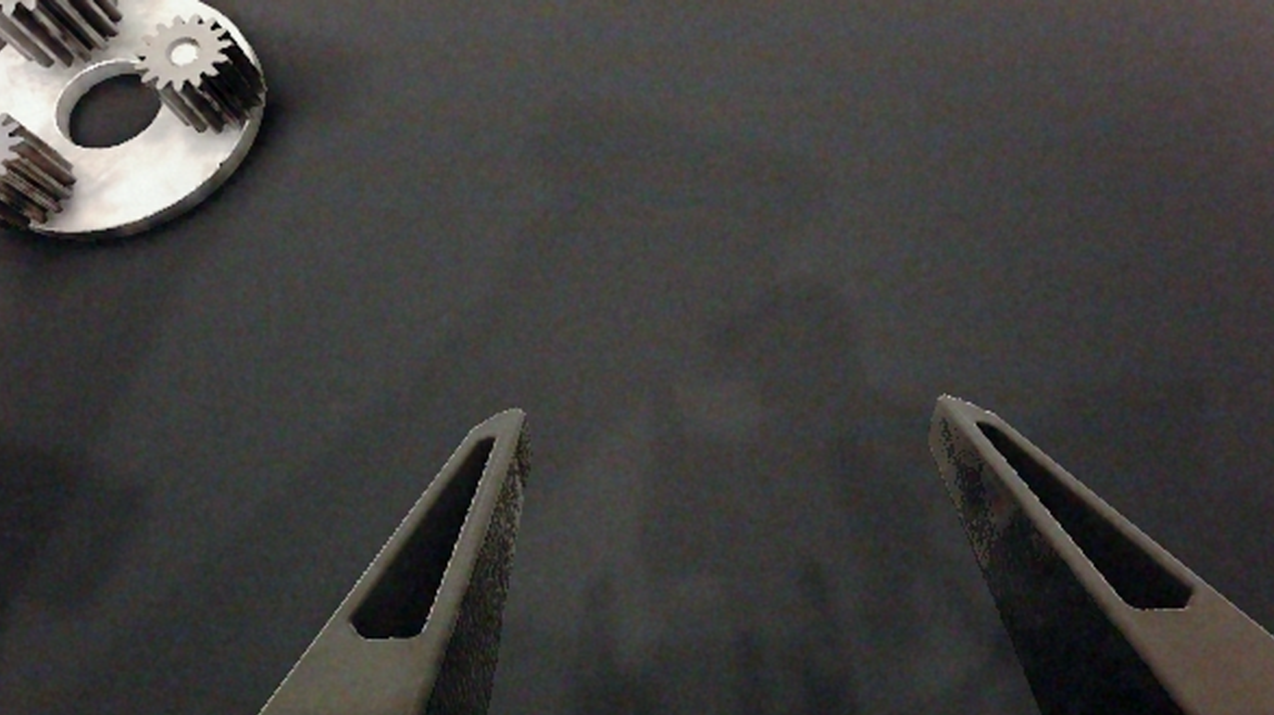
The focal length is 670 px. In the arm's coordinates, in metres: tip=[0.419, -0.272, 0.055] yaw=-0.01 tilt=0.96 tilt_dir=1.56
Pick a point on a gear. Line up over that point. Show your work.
Gear: pixel (222, 98)
Going straight down, the gripper lands at: (703, 531)
Error right in the picture ≈ -0.207 m
Error up in the picture ≈ 0.199 m
Picture right, in the arm's axes = (cos(yaw), sin(yaw)) = (cos(-0.01), sin(-0.01)) = (1.000, -0.010)
Picture up, in the arm's axes = (-sin(yaw), cos(yaw)) = (0.010, 1.000)
Move = error right * picture right + error up * picture up = -0.207 * (1.000, -0.010) + 0.199 * (0.010, 1.000) = (-0.205, 0.201) m
Goal = tip + move = (0.419, -0.272) + (-0.205, 0.201) = (0.214, -0.071) m
Length of the move = sqrt((-0.205)^2 + 0.201^2) = 0.287 m
Lined up to begin with (within 0.02 m)? 0.287 >= 0.02, so no
